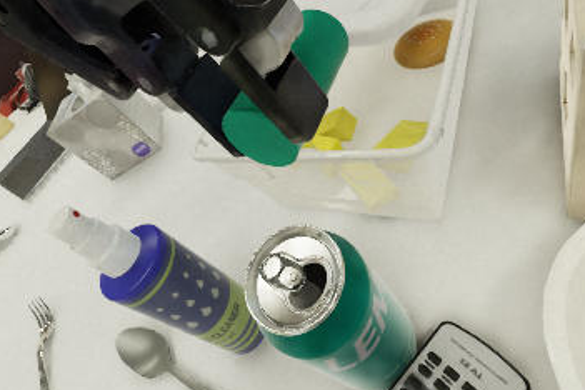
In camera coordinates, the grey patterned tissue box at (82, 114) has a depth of 515 millimeters.
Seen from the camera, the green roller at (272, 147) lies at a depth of 120 millimeters.
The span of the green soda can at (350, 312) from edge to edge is 59 millimeters.
